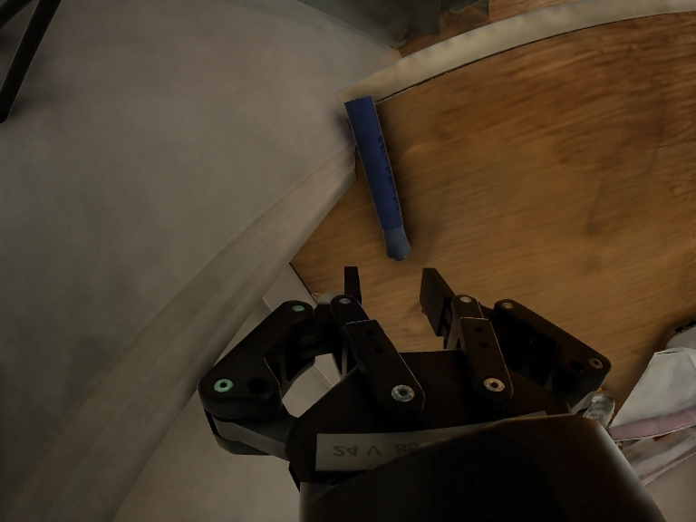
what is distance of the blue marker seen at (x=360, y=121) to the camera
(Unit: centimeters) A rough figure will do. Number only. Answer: 18
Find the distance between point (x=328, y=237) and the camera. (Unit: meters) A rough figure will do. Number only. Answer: 0.25
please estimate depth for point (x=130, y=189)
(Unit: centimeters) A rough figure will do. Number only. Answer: 6
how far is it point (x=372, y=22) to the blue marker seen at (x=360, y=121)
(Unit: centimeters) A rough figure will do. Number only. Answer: 34
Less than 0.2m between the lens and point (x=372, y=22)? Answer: No
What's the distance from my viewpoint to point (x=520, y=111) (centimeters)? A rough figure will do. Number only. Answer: 16
